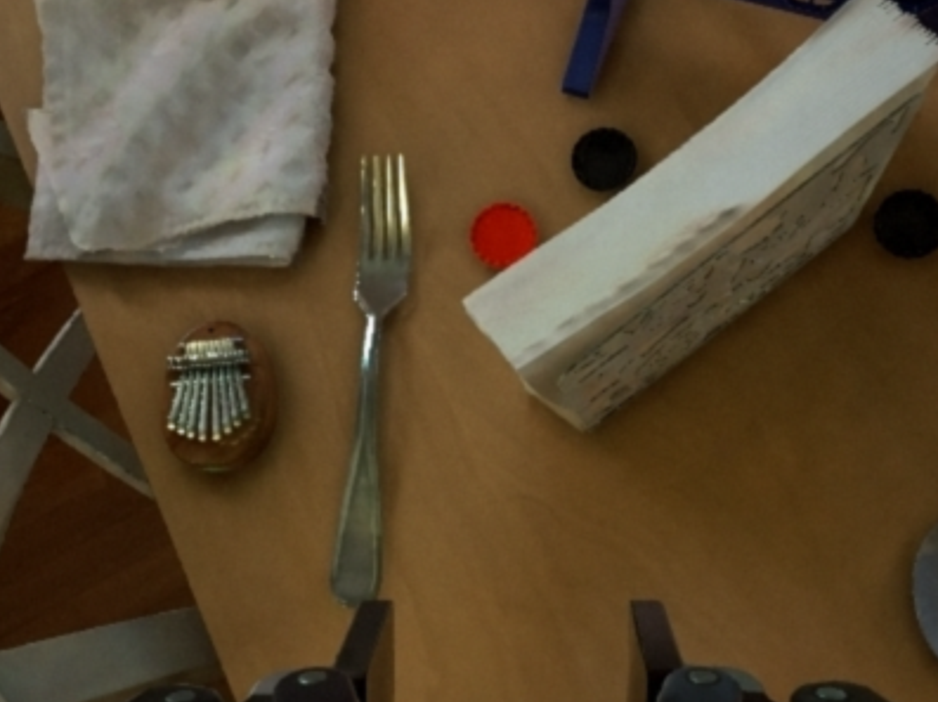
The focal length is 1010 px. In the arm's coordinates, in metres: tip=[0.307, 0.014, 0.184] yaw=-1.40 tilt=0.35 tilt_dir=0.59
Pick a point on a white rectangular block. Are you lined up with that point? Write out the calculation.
White rectangular block: at (882, 143)
Going straight down, the gripper lands at: (600, 600)
Error right in the picture ≈ 0.109 m
Error up in the picture ≈ 0.157 m
Picture right, in the arm's axes = (cos(yaw), sin(yaw)) = (cos(-1.40), sin(-1.40)) = (0.170, -0.985)
Picture up, in the arm's axes = (-sin(yaw), cos(yaw)) = (0.985, 0.170)
Move = error right * picture right + error up * picture up = 0.109 * (0.170, -0.985) + 0.157 * (0.985, 0.170) = (0.173, -0.081) m
New position = tip + move = (0.307, 0.014) + (0.173, -0.081) = (0.480, -0.067) m
Distance to move = sqrt(0.173^2 + (-0.081)^2) = 0.191 m
Lined up (within 0.02 m)? 0.191 >= 0.02, so no
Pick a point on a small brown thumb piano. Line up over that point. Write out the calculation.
Small brown thumb piano: at (213, 386)
Going straight down, the gripper lands at: (600, 600)
Error right in the picture ≈ -0.175 m
Error up in the picture ≈ 0.095 m
Picture right, in the arm's axes = (cos(yaw), sin(yaw)) = (cos(-1.40), sin(-1.40)) = (0.170, -0.985)
Picture up, in the arm's axes = (-sin(yaw), cos(yaw)) = (0.985, 0.170)
Move = error right * picture right + error up * picture up = -0.175 * (0.170, -0.985) + 0.095 * (0.985, 0.170) = (0.064, 0.189) m
New position = tip + move = (0.307, 0.014) + (0.064, 0.189) = (0.371, 0.203) m
Distance to move = sqrt(0.064^2 + 0.189^2) = 0.200 m
Lined up before the move (within 0.02 m)? 0.200 >= 0.02, so no
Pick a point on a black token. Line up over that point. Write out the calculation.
Black token: at (617, 154)
Going straight down, the gripper lands at: (600, 600)
Error right in the picture ≈ 0.013 m
Error up in the picture ≈ 0.206 m
Picture right, in the arm's axes = (cos(yaw), sin(yaw)) = (cos(-1.40), sin(-1.40)) = (0.170, -0.985)
Picture up, in the arm's axes = (-sin(yaw), cos(yaw)) = (0.985, 0.170)
Move = error right * picture right + error up * picture up = 0.013 * (0.170, -0.985) + 0.206 * (0.985, 0.170) = (0.205, 0.022) m
New position = tip + move = (0.307, 0.014) + (0.205, 0.022) = (0.512, 0.036) m
Distance to move = sqrt(0.205^2 + 0.022^2) = 0.206 m
Lined up before the move (within 0.02 m)? 0.206 >= 0.02, so no
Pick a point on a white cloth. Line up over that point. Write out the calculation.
White cloth: at (124, 138)
Going straight down, the gripper lands at: (600, 600)
Error right in the picture ≈ -0.228 m
Error up in the picture ≈ 0.219 m
Picture right, in the arm's axes = (cos(yaw), sin(yaw)) = (cos(-1.40), sin(-1.40)) = (0.170, -0.985)
Picture up, in the arm's axes = (-sin(yaw), cos(yaw)) = (0.985, 0.170)
Move = error right * picture right + error up * picture up = -0.228 * (0.170, -0.985) + 0.219 * (0.985, 0.170) = (0.177, 0.262) m
New position = tip + move = (0.307, 0.014) + (0.177, 0.262) = (0.484, 0.276) m
Distance to move = sqrt(0.177^2 + 0.262^2) = 0.316 m
Lined up before the move (within 0.02 m)? 0.316 >= 0.02, so no
